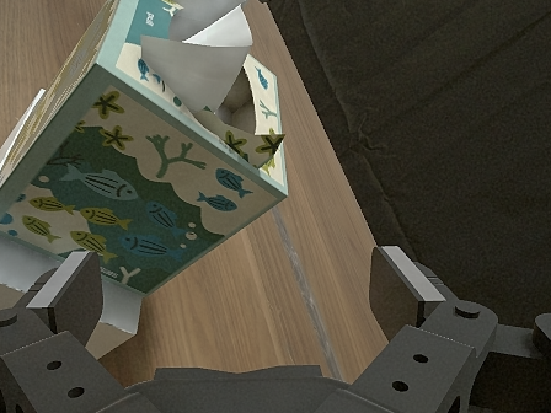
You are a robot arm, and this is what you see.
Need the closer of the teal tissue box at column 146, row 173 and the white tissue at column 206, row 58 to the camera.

The white tissue

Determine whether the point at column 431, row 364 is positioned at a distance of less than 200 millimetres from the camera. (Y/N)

Y

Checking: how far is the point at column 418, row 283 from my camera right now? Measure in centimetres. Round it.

12 centimetres

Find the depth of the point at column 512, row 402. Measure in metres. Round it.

0.10 metres

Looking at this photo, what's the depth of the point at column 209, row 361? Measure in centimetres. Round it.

42 centimetres

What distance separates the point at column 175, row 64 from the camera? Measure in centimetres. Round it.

20 centimetres

